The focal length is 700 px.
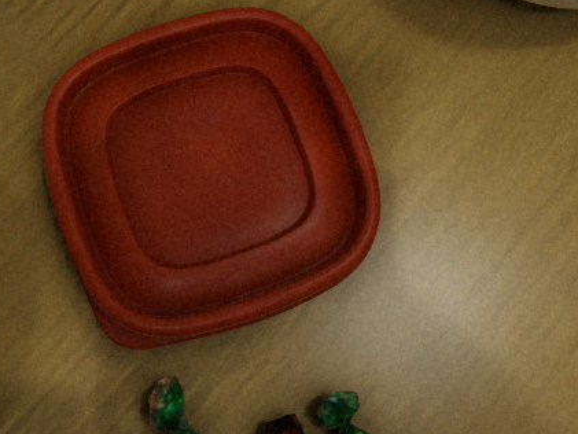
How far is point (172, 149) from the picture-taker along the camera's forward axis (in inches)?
9.82

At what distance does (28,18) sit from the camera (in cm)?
25.9

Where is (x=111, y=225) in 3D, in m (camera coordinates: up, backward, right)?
(-0.003, -0.239, -0.062)

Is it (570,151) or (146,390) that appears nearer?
(146,390)

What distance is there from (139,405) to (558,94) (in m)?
0.192

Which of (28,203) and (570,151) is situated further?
(570,151)

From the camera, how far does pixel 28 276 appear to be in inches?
9.47

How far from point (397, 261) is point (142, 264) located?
9.1 cm

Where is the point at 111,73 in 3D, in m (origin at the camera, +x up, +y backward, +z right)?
(0.054, -0.254, -0.066)

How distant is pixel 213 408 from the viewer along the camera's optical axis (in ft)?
0.786

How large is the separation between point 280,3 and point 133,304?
0.129m

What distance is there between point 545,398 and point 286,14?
16.6 cm

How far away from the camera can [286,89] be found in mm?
255

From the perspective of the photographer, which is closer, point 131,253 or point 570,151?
point 131,253

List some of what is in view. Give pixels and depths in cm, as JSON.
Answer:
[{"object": "red plastic lid", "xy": [169, 219], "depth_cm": 24.4}]

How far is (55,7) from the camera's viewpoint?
0.858 ft

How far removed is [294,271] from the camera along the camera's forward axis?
24.6 cm

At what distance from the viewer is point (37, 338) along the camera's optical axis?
9.33 inches
